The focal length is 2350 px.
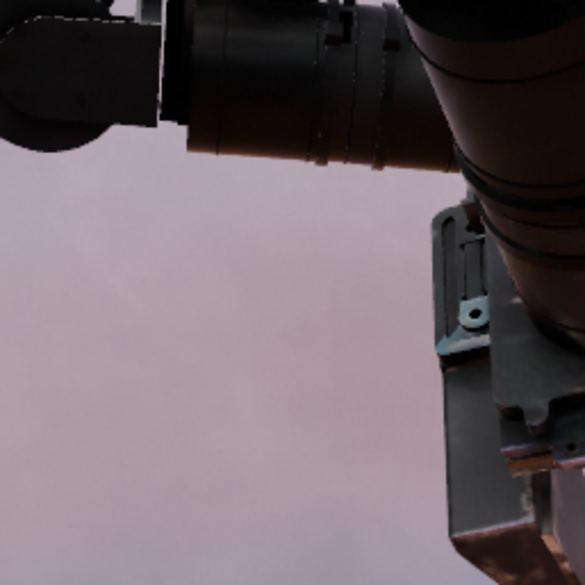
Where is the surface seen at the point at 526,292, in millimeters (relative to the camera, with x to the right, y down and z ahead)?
(55, 0, 546)

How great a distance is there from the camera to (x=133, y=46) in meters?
0.804

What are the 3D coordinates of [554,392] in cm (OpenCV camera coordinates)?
(6.1, 2.3, 54.6)

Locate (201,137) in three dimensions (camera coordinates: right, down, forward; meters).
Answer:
(-0.032, -0.054, 0.833)

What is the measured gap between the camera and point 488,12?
1.577ft

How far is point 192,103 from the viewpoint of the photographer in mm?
823

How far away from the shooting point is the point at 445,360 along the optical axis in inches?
23.28

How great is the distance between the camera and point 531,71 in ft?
1.570

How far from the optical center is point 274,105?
2.702ft

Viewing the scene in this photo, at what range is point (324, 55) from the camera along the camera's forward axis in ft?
2.698

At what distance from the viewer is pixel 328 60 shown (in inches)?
32.29

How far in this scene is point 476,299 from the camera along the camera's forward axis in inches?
23.52
